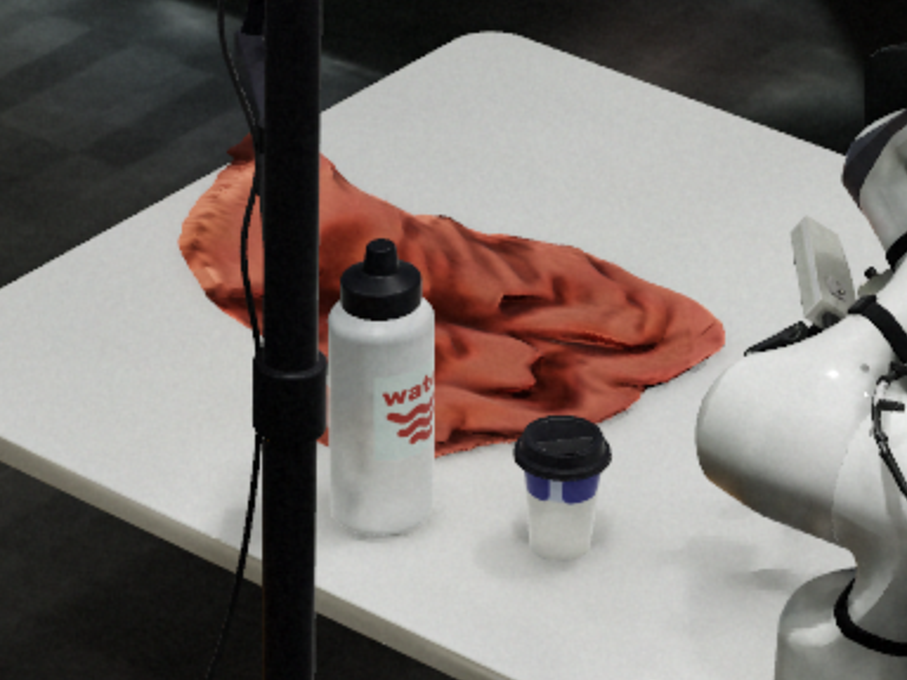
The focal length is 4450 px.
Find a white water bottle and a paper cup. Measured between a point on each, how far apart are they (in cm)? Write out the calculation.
White water bottle: at (390, 371), depth ~ 366.1 cm
Paper cup: at (551, 515), depth ~ 368.1 cm
Difference in the image plane ~ 17.9 cm
Depth difference = 368.1 - 366.1 = 2.0 cm
Straight-line distance = sqrt(difference in the image plane**2 + depth difference**2) = sqrt(17.9**2 + 2.0**2) = 18.0 cm
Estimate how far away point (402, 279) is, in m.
3.651
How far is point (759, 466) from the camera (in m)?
2.892
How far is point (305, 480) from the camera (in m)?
2.845
